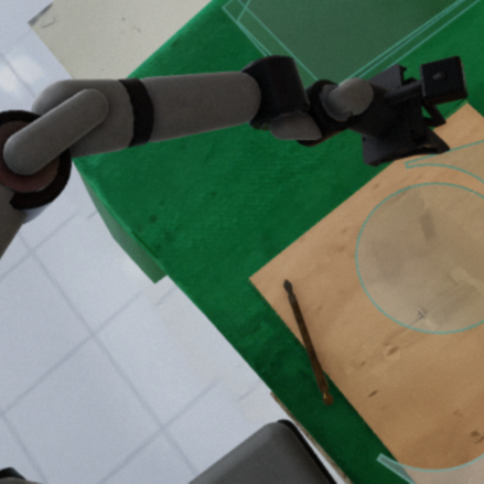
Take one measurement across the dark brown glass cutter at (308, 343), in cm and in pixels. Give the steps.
Actual span: about 15.4 cm
Edges: (286, 279), (330, 405)
Span in pixels = sqrt((330 - 286)^2 + (405 - 279)^2) = 133 px
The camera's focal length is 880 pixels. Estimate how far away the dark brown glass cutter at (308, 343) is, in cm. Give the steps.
Distance from the camera = focal length * actual span / span in pixels = 880 * 15.4 / 133 = 101.9 cm
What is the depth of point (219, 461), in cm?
166.2
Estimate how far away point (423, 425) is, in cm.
94.6
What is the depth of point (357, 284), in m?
1.03
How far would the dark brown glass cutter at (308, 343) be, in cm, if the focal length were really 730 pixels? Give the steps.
Distance from the camera = focal length * actual span / span in pixels = 730 * 15.4 / 133 = 84.5 cm
